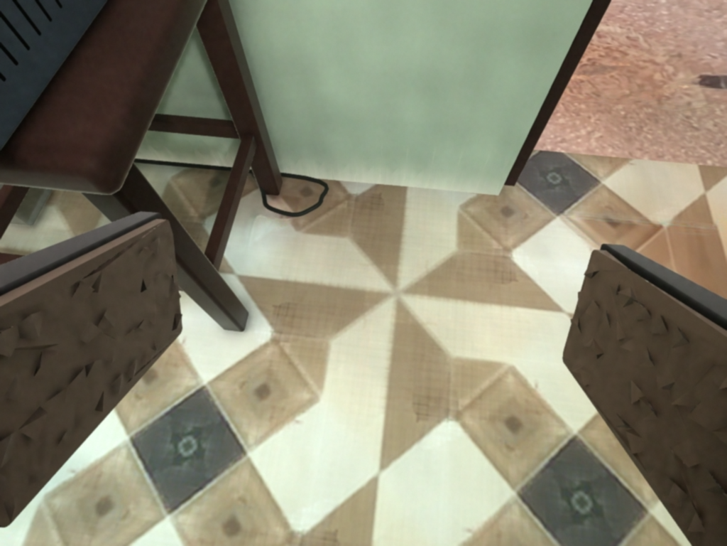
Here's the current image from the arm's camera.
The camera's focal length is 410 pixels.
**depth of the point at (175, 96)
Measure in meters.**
About 0.708 meters from the camera.

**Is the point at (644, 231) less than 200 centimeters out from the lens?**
yes

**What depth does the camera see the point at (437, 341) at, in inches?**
About 28.1 inches from the camera.

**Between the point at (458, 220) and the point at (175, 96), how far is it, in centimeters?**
Looks like 55.9 centimeters.

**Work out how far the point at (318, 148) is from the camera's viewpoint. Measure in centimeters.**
I'd say 77.9 centimeters.

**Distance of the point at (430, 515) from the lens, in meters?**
0.604 meters from the camera.

